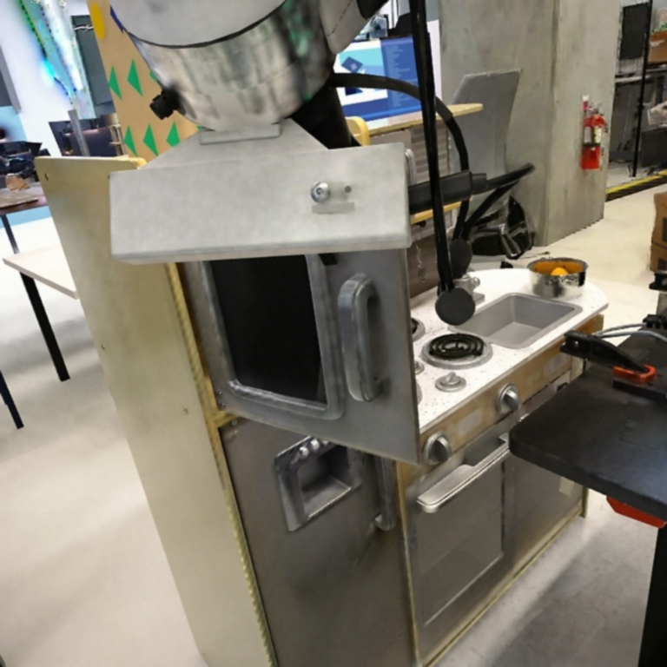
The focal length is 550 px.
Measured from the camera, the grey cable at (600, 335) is 665mm away.
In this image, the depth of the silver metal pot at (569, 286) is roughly 1212mm.
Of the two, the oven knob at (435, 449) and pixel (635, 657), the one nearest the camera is the oven knob at (435, 449).
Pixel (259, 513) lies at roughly 688mm from the camera.
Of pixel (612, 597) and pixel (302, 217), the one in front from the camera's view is pixel (302, 217).
